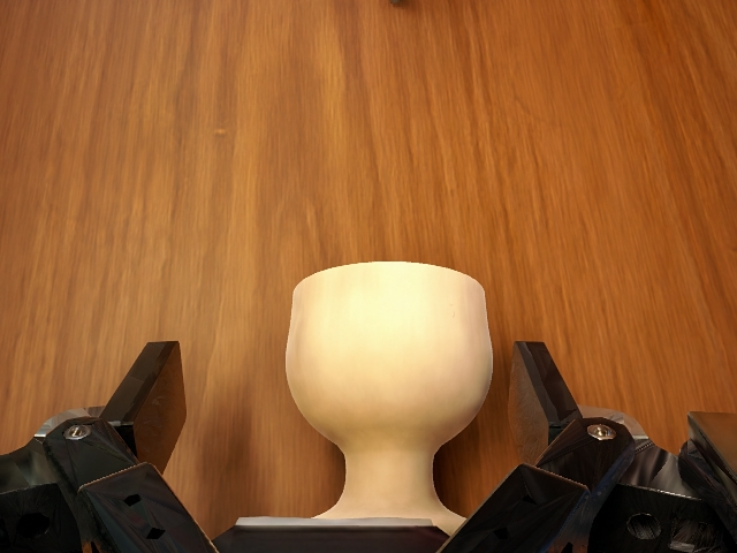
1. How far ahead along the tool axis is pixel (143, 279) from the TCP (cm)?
3.3
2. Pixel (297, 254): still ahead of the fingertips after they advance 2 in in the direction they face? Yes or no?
No.
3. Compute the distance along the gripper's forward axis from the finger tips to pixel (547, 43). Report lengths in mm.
91
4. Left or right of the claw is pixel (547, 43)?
right
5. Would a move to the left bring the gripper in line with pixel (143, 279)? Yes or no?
Yes.
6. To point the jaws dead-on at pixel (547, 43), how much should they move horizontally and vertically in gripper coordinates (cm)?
6.5 right, 7.0 up
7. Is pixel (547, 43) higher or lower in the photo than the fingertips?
Higher.
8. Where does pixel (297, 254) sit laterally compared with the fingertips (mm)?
15 left
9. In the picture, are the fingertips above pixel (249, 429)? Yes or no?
Yes.
